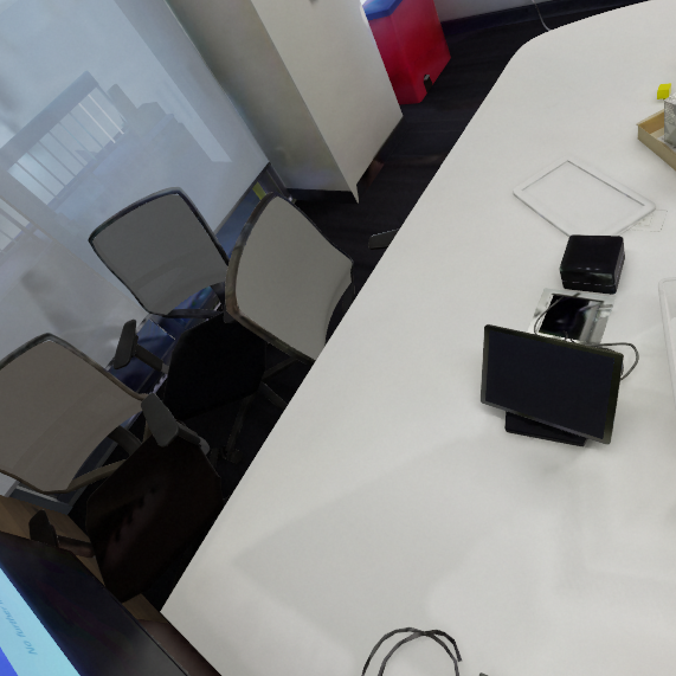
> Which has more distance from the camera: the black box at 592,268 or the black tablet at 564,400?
the black box
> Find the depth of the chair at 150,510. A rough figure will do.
roughly 1.7 m
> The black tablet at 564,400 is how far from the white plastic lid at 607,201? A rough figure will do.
roughly 0.6 m
